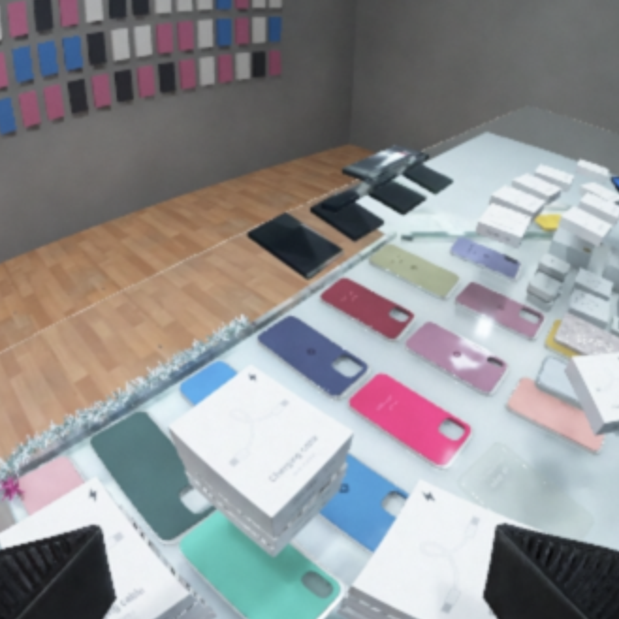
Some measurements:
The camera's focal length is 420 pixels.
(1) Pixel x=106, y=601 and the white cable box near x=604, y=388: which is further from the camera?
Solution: The white cable box near x=604, y=388.
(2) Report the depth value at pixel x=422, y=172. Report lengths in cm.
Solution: 67.2 cm.
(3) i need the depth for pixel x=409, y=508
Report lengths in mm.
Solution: 192 mm.
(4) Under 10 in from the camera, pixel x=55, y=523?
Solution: Yes.
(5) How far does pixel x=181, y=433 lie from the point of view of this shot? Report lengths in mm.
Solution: 221 mm.
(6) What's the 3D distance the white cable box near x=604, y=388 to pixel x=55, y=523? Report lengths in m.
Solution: 0.417 m.
